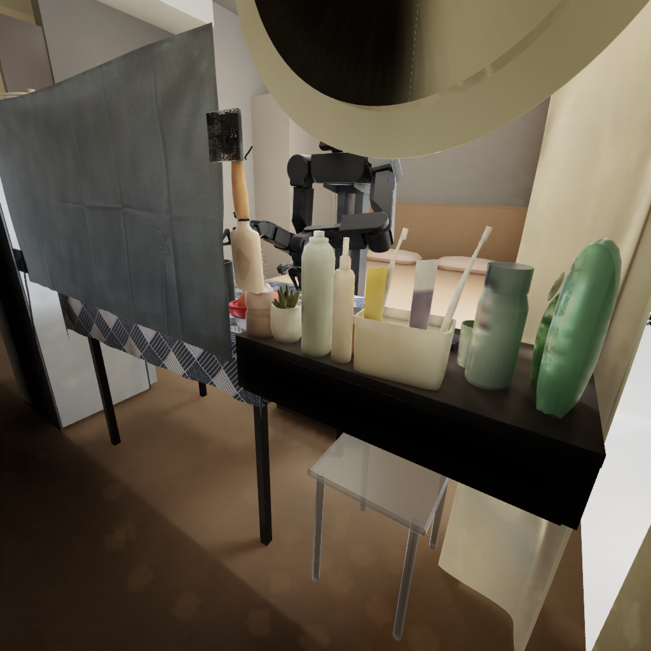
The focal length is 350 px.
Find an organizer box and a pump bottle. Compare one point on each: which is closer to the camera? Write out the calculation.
Organizer box: pixel (424, 353), depth ≈ 55.5 cm
Pump bottle: pixel (344, 318), depth ≈ 62.5 cm
Depths: 55.5 < 62.5
Answer: organizer box
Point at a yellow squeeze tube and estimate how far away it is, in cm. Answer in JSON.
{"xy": [376, 305], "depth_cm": 60.3}
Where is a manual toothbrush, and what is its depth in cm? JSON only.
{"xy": [444, 326], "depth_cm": 58.0}
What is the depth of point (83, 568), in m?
1.09
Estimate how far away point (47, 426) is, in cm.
174.4
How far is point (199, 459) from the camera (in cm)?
155.4
